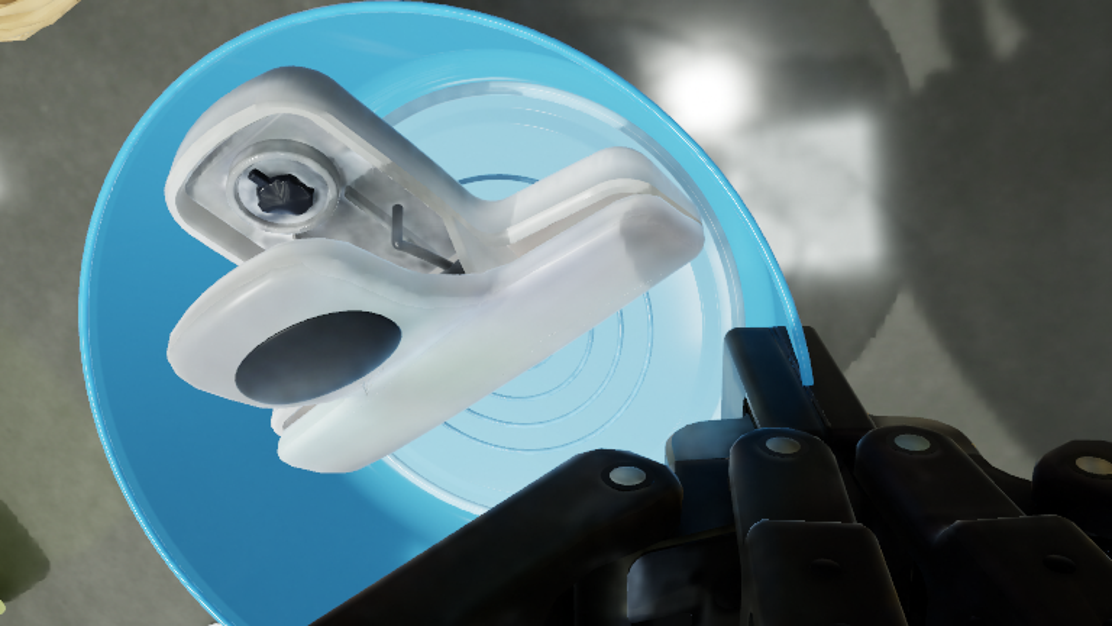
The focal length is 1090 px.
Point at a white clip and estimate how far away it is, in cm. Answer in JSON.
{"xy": [485, 290], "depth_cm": 16.6}
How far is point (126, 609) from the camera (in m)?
0.32
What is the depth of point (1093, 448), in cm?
12.1
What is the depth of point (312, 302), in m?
0.14
